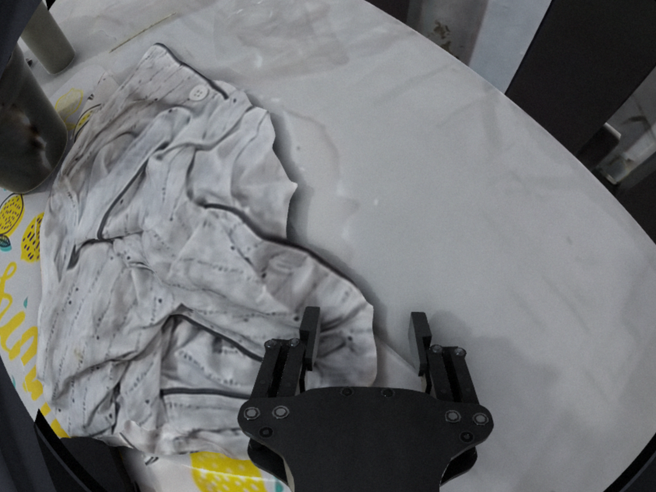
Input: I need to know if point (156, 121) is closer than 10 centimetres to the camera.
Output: No
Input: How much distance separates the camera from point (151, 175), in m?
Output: 0.220
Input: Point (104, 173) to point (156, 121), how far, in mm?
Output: 54
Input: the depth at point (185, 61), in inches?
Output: 10.6
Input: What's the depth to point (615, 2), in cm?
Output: 19.1
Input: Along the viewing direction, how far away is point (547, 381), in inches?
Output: 7.1
